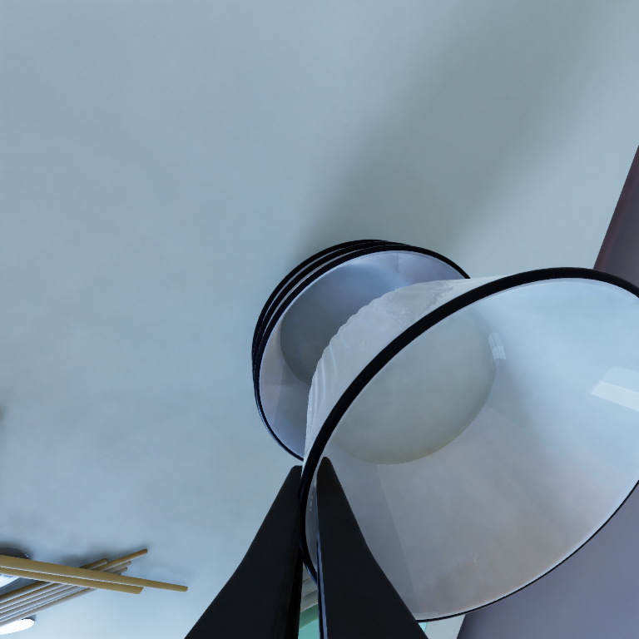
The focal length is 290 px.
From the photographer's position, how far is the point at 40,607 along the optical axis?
0.217m

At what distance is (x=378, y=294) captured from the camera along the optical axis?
0.566 feet

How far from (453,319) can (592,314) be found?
0.045 meters

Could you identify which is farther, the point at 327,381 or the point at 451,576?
the point at 451,576

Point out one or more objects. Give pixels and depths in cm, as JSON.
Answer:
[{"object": "wooden chopstick", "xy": [31, 605], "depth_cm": 21.3}]

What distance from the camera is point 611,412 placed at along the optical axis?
0.311 ft

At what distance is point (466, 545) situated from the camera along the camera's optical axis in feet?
0.351

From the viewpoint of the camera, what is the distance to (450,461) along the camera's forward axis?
131 mm

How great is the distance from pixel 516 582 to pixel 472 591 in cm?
1.5

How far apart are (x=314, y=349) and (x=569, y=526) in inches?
5.09

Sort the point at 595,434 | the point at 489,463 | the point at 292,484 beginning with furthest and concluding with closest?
the point at 489,463 > the point at 595,434 > the point at 292,484

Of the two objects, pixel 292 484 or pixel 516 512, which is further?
pixel 516 512

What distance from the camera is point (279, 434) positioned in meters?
0.127

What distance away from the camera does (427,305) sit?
0.062m

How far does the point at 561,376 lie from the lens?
0.105 meters

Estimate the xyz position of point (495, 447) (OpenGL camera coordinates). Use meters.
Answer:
(0.077, -0.056, -0.125)

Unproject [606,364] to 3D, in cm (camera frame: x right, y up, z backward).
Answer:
(9.1, -1.4, -9.0)

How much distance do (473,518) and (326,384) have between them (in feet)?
0.307
